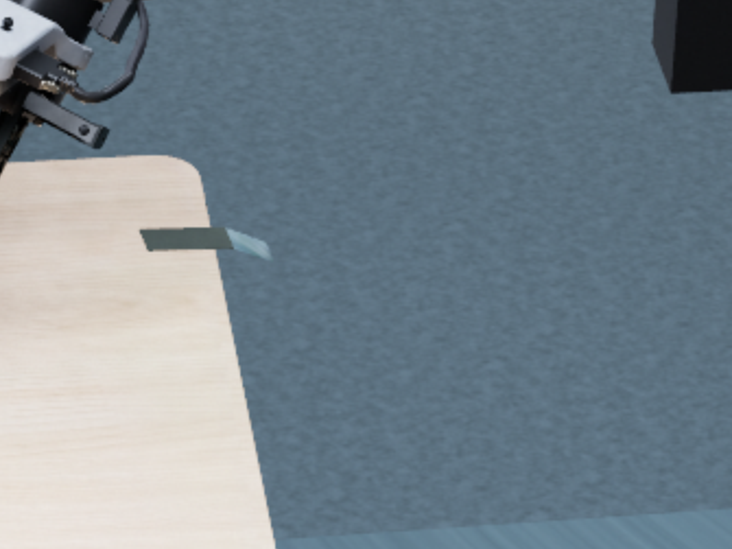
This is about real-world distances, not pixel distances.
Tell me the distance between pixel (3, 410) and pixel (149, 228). 0.18 meters
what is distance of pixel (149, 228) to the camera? 2.36 meters
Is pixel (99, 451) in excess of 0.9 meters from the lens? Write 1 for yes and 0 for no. 1
